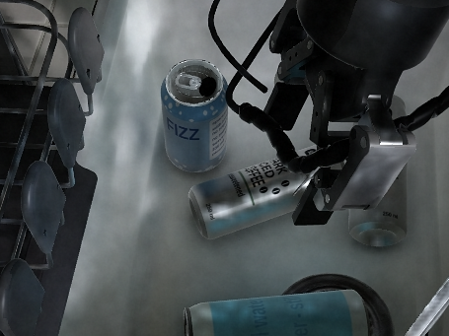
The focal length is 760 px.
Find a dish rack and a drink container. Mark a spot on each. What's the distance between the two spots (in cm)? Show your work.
Dish rack: pixel (43, 196), depth ≈ 43.3 cm
Drink container: pixel (205, 120), depth ≈ 71.8 cm
Offset across the image ≈ 9.6 cm
Depth offset = 71.8 - 43.3 = 28.5 cm
Total distance = √(offset across the image² + depth offset²) = √(9.6² + 28.5²) = 30.1 cm
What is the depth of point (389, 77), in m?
0.376
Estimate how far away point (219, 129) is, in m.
0.747
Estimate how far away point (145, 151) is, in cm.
77.0
